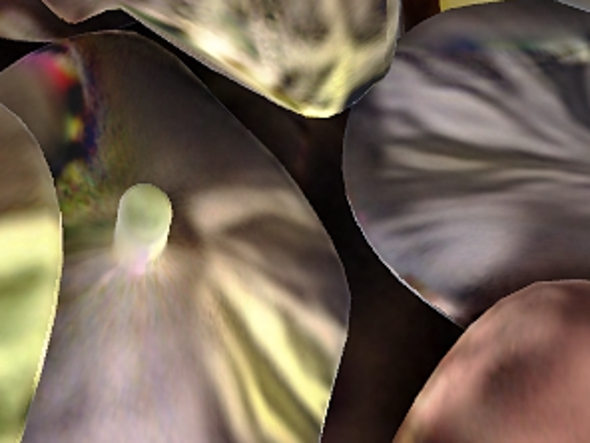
Question: Need depth of the spot at pixel (68, 156) from the camera. In m, please.
Answer: 0.112 m

Question: Estimate the true distance between the spot at pixel (80, 406) and the spot at pixel (405, 212). In m, please.
Answer: 0.075 m

Question: Need depth of the spot at pixel (112, 20) from the camera. In m, please.
Answer: 0.159 m

Question: Report the depth value at the spot at pixel (96, 176). In m, please.
Answer: 0.109 m

Question: How far does the camera sit from the spot at pixel (405, 212) in m?
Answer: 0.130 m

Question: What's the z-distance of the spot at pixel (80, 406) from the camera in m?
Answer: 0.089 m

Question: camera to the spot at pixel (535, 126) distance pls
In m, please.
Answer: 0.155 m

Question: Let me know the depth of the spot at pixel (114, 50). In m, please.
Answer: 0.137 m

